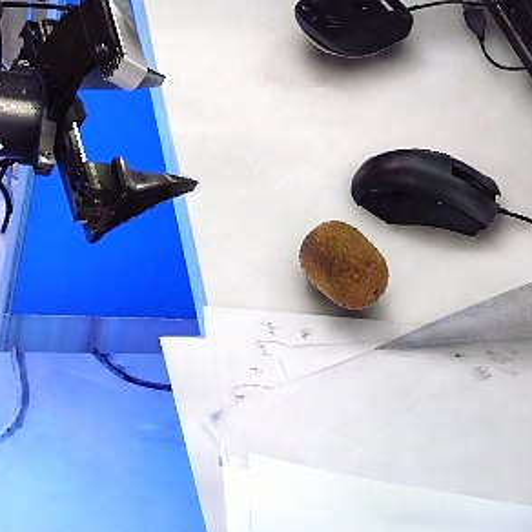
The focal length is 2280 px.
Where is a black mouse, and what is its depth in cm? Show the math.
Pixel: (458, 195)
Endpoints: (353, 178), (495, 200)
Size in the image = sqrt((495 - 353)^2 + (200 - 178)^2) = 144 px
Physical size: about 11.2 cm
Depth = focal length * physical size / size in the image = 2280 * 11.2 / 144 = 177.3 cm
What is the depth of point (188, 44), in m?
1.872
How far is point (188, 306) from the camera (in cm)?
262.2
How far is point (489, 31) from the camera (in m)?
1.965
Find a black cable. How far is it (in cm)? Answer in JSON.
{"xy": [472, 13], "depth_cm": 196.4}
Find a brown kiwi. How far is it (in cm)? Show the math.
Pixel: (367, 272)
Endpoints: (309, 233), (380, 297)
Size in the image = sqrt((380 - 309)^2 + (297 - 233)^2) = 96 px
Physical size: about 7.0 cm
Depth = focal length * physical size / size in the image = 2280 * 7.0 / 96 = 166.2 cm
